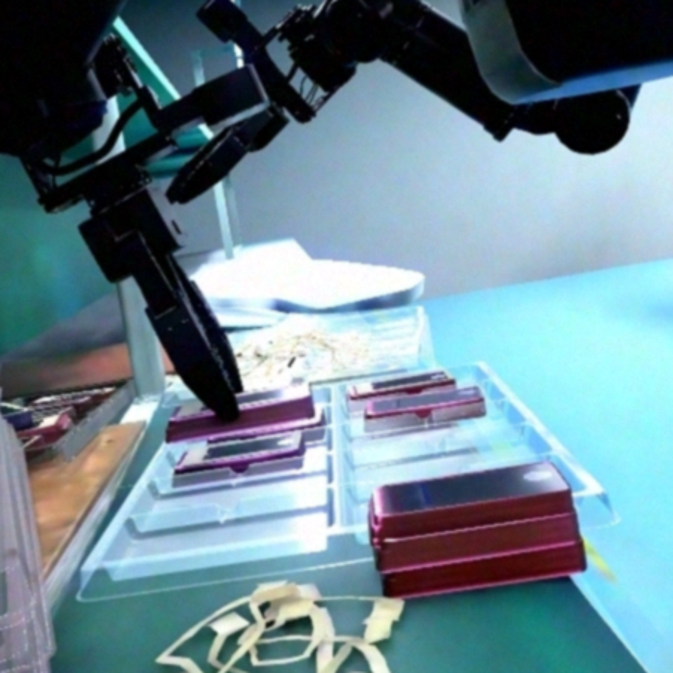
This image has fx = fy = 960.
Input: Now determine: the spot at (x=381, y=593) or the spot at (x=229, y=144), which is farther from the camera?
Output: The spot at (x=229, y=144), I'd say.
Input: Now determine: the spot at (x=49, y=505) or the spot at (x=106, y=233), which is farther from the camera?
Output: The spot at (x=49, y=505), I'd say.
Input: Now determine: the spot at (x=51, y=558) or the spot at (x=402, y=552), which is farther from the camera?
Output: The spot at (x=51, y=558), I'd say.
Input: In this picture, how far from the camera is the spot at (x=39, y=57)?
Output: Close to 49.1 centimetres.
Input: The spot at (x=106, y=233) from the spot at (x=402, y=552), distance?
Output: Just about 29.2 centimetres.
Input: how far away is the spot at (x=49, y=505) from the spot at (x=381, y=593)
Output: Close to 33.6 centimetres.
